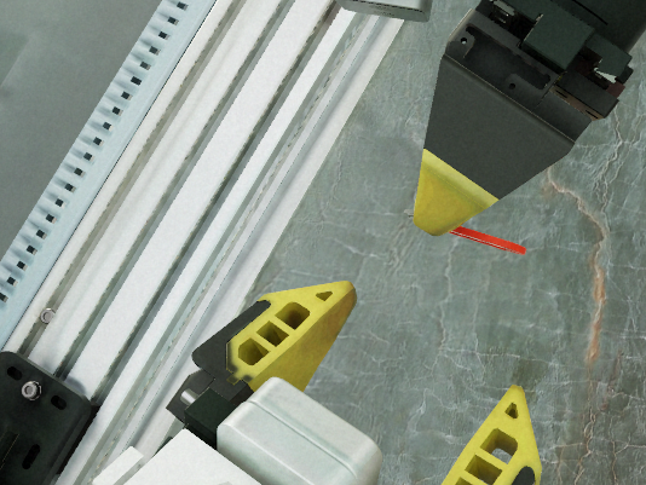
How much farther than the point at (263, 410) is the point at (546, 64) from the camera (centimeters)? About 10.1 cm further away.
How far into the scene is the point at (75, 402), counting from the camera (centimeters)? 52.5 cm or so.
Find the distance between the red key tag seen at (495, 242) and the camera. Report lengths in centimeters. Around 37.4 cm.
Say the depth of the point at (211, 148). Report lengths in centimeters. Depth: 56.4 cm.
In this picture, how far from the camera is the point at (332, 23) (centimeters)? The camera is 56.6 cm from the point at (332, 23).
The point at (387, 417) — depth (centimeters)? Its depth is about 50.9 cm.
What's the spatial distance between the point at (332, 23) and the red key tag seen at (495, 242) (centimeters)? About 24.7 cm.
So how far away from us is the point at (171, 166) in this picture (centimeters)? Its depth is about 56.6 cm.
